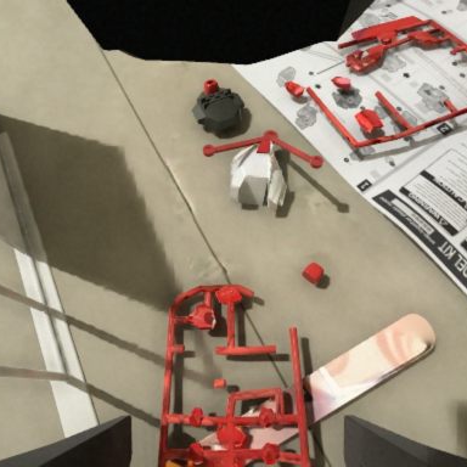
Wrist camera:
Would the gripper still be short of the black torso assembly at x=225, y=105 after advancing 5 centimetres in the direction it points? Reply YES or NO.
=> YES
Distance between end-effector fingertips and the red parts runner at x=234, y=435? Answer in cm.
=> Distance from the claw tips to the red parts runner at x=234, y=435 is estimated at 0.7 centimetres.
camera to the surface at x=123, y=153 distance pls
Answer in cm.
=> The camera is separated from the surface at x=123, y=153 by 17.4 centimetres.
How far left or right of the fingertips is the black torso assembly at x=225, y=105? Answer in cm.
=> The TCP must translate sideways to align with the black torso assembly at x=225, y=105, by 0.7 centimetres left.
